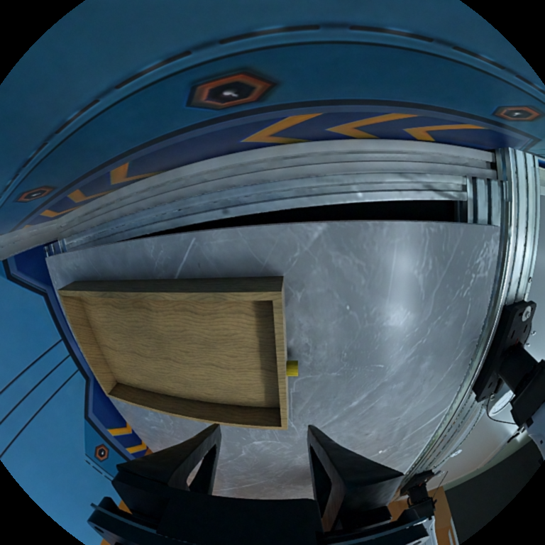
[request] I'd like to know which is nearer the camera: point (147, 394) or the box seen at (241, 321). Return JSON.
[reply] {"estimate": "box seen at (241, 321)"}
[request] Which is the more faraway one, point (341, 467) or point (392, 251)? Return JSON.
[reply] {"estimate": "point (392, 251)"}
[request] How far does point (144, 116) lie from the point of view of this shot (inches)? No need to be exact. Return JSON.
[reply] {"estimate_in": 3}
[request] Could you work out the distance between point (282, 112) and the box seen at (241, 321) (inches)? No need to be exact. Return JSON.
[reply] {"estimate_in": 8}
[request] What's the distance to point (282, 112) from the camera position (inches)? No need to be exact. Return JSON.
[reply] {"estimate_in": 5}
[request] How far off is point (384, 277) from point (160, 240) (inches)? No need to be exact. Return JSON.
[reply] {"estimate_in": 10}
